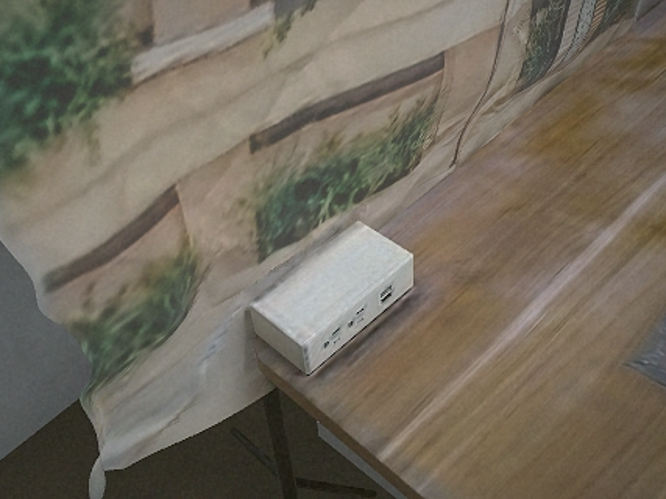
the point at (526, 46) distance from viewpoint: 79 cm
the white box near (364, 275) depth: 68 cm
less depth (the point at (662, 172) vs the point at (365, 470)): The point at (365, 470)
the point at (540, 265) minus the point at (195, 75) depth: 26 cm
distance between the white box near (364, 275) and the point at (365, 470): 17 cm
the point at (577, 345) camera depth: 68 cm
the point at (195, 75) to the point at (577, 345) dist: 41 cm
